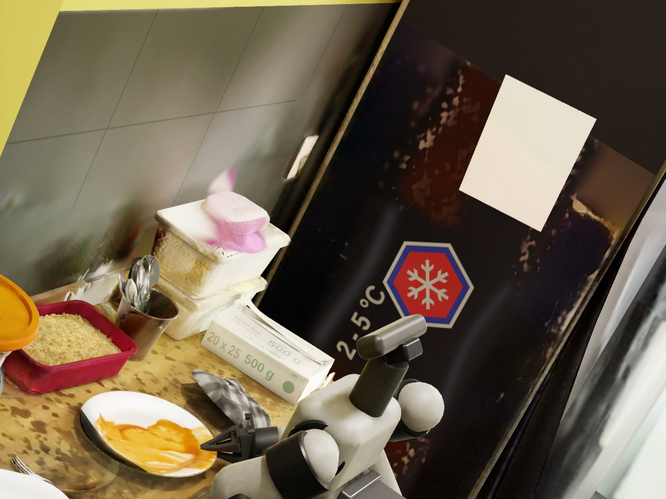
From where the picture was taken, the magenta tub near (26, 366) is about 268 centimetres away.
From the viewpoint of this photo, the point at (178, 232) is 305 centimetres away.
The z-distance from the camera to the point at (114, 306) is 314 centimetres.
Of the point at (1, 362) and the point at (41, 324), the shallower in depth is the point at (1, 362).
